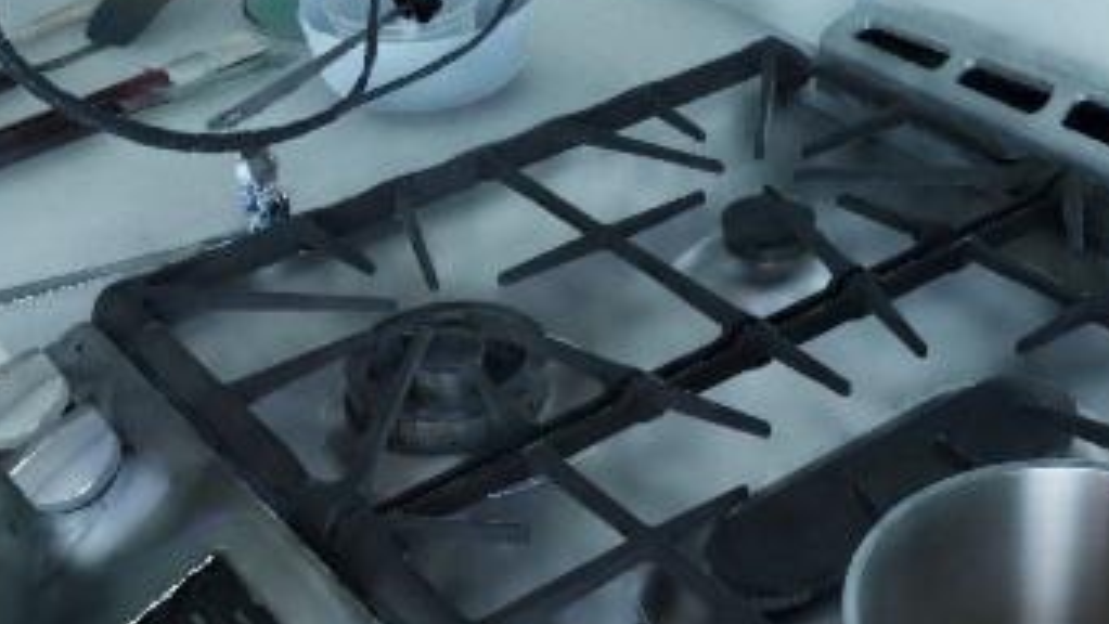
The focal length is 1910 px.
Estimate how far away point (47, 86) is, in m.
0.866
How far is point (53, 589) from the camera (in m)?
0.936
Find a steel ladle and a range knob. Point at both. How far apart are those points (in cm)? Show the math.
Steel ladle: pixel (265, 206), depth ≈ 119.8 cm
Range knob: pixel (89, 453), depth ≈ 97.9 cm
Gap in the image plane ≈ 13.0 cm
Depth gap = 119.8 - 97.9 = 21.9 cm
Straight-line distance = sqrt(gap in the image plane^2 + depth gap^2) = sqrt(13.0^2 + 21.9^2) = 25.5 cm
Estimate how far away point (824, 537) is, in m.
0.935
